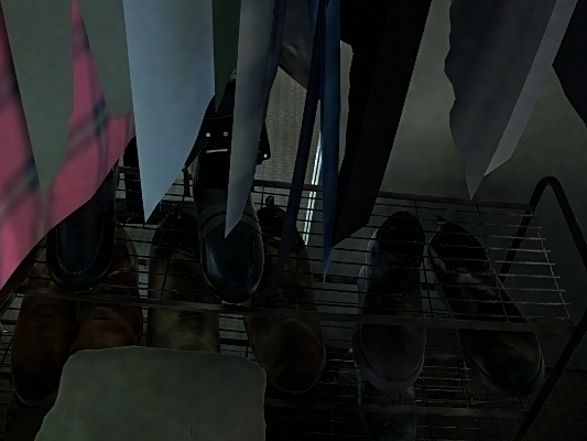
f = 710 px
Tell me the distance from the viewpoint to the black jacket seen at (388,22).
a: 45.7 centimeters
b: 83.1 centimeters
c: 151.0 centimeters

a: 45.7 centimeters

How far back from the lens is the blue shirt seen at (328,88)?
a: 28.0 centimeters
b: 52.4 centimeters
c: 98.2 centimeters
d: 184.0 centimeters

b: 52.4 centimeters

Camera distance of the grey garment seen at (500,49)?
a: 54.9 centimeters
b: 108.7 centimeters
c: 215.4 centimeters
d: 426.8 centimeters

a: 54.9 centimeters

Tell me the distance between the camera and the shoe rack seen at (552,181).
a: 192.3 centimeters
b: 63.4 centimeters
c: 110.4 centimeters

c: 110.4 centimeters

Which sits in front relative to the camera, the spot at (405,143) or the spot at (247,396)?
a: the spot at (405,143)
b: the spot at (247,396)

b: the spot at (247,396)

how much deeper in the frame is the spot at (576,223) than the spot at (549,17)
a: 33.3 centimeters
b: 167.3 centimeters
c: 57.0 centimeters
d: 97.7 centimeters

c: 57.0 centimeters

